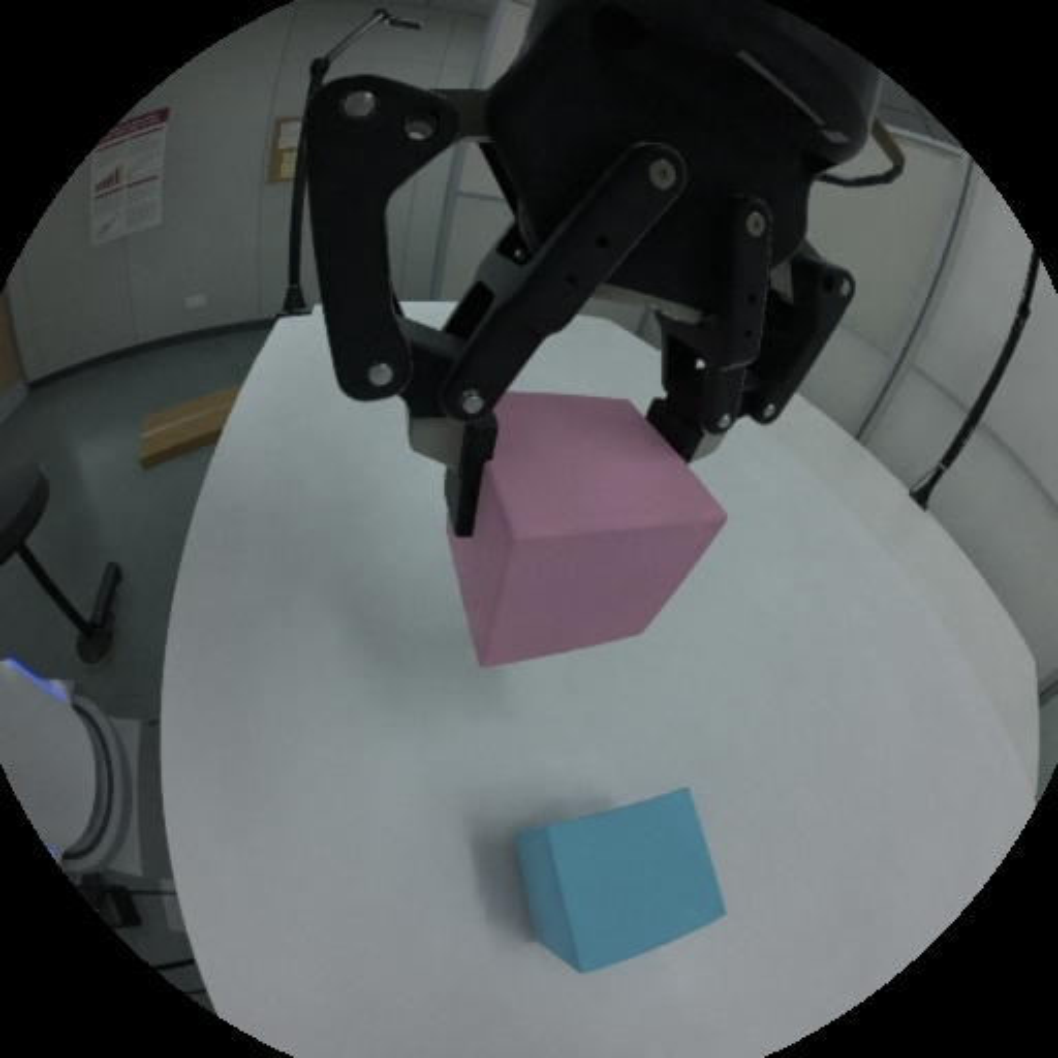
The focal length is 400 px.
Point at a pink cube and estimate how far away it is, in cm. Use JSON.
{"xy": [581, 563], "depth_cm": 8.9}
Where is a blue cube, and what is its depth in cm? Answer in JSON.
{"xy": [623, 879], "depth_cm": 9.6}
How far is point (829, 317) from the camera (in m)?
0.08
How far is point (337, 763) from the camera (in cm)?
15.5
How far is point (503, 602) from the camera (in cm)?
9.1
